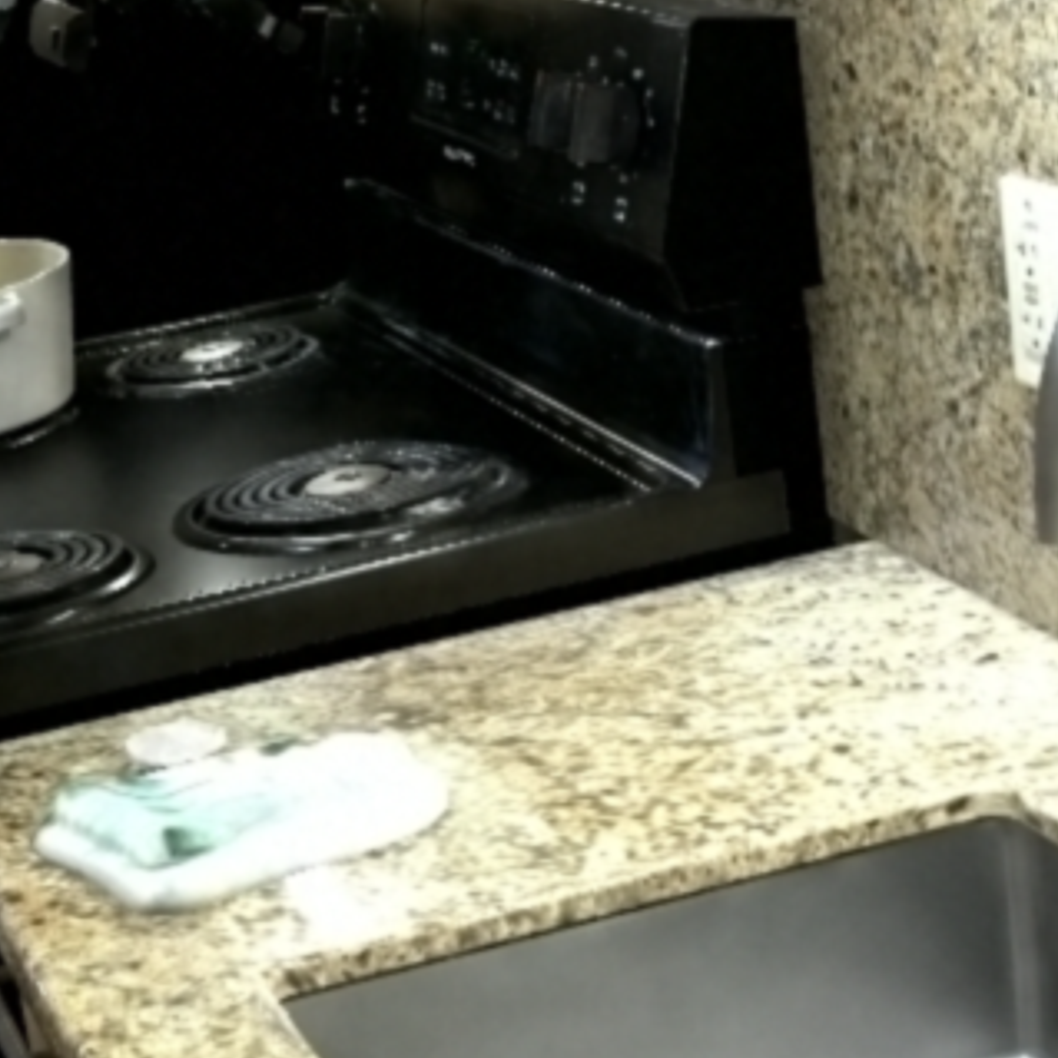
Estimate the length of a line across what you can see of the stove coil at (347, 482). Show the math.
True size ≈ 18.1 cm
Edges: (206, 511), (480, 456)
Size in pixels = √((480 − 206)² + (511 − 456)²) = 279 px
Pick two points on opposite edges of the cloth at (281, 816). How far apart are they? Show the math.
True size ≈ 20.5 cm
Edges: (53, 862), (444, 784)
Size in pixels = √((444 − 53)² + (862 − 784)²) = 399 px
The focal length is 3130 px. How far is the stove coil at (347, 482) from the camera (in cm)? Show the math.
Distance from the camera = focal length × true size / size in pixels = 3130 × 18.1 / 279 = 203.1 cm
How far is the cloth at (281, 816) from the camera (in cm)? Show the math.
Distance from the camera = focal length × true size / size in pixels = 3130 × 20.5 / 399 = 160.8 cm
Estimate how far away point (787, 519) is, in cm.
194.3
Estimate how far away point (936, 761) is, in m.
1.592
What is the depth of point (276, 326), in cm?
248.6
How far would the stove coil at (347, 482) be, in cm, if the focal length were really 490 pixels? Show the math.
Distance from the camera = focal length × true size / size in pixels = 490 × 18.1 / 279 = 31.8 cm
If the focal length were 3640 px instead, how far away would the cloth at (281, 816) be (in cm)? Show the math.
Distance from the camera = focal length × true size / size in pixels = 3640 × 20.5 / 399 = 187.0 cm
